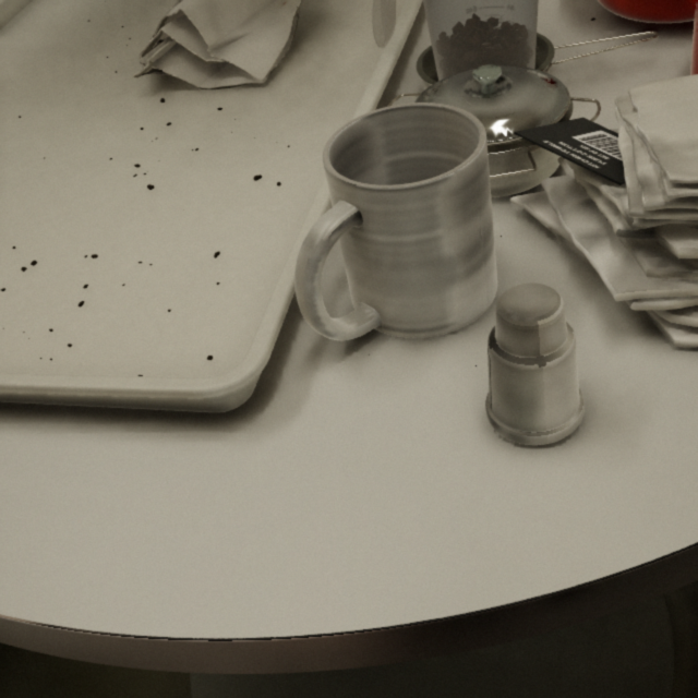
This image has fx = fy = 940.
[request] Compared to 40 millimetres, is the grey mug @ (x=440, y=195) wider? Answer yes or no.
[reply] Yes.
